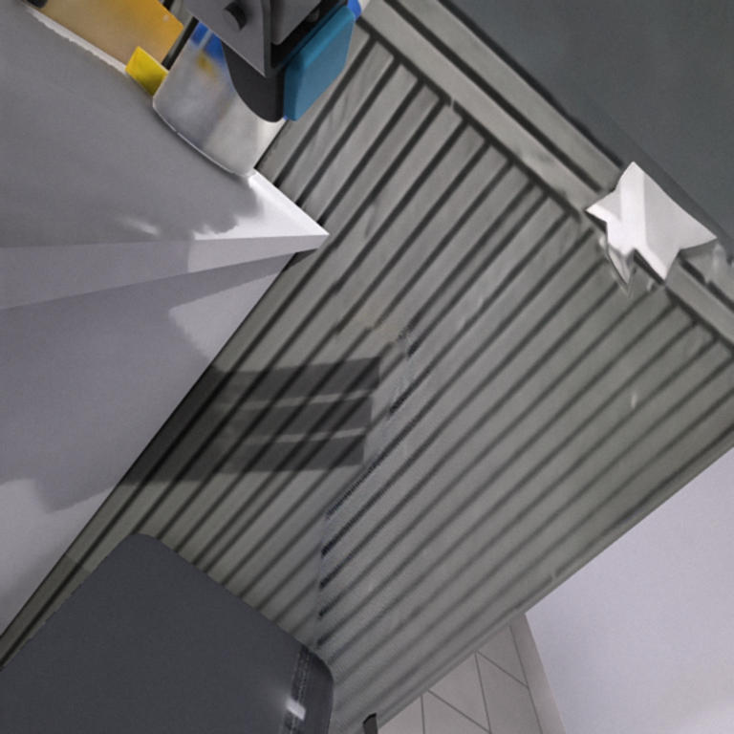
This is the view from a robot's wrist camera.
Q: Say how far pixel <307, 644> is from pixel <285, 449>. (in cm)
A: Straight line: 26.0 cm.
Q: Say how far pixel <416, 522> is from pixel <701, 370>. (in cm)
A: Straight line: 31.7 cm.
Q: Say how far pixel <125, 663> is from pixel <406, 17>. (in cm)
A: Straight line: 59.2 cm.
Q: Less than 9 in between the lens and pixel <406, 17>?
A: No.
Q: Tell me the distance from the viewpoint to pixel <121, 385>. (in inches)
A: Looks like 10.1 in.
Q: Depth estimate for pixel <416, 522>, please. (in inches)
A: I'd say 20.1 in.
